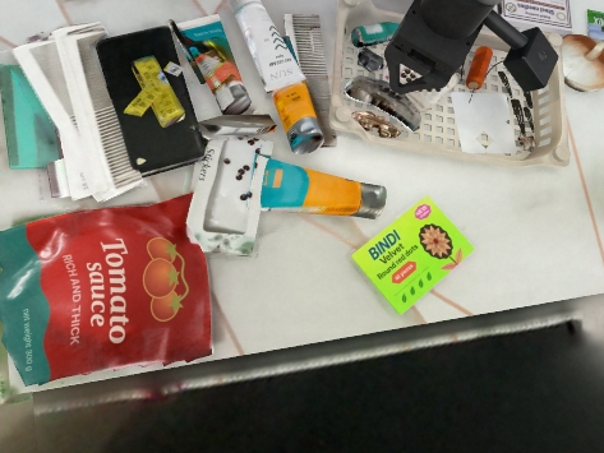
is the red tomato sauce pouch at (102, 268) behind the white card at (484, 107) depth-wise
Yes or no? No.
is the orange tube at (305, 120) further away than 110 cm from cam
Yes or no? No.
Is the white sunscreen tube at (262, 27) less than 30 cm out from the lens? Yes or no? No.
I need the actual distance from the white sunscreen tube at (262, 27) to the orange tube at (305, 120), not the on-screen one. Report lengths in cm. Looks like 12.3 cm.
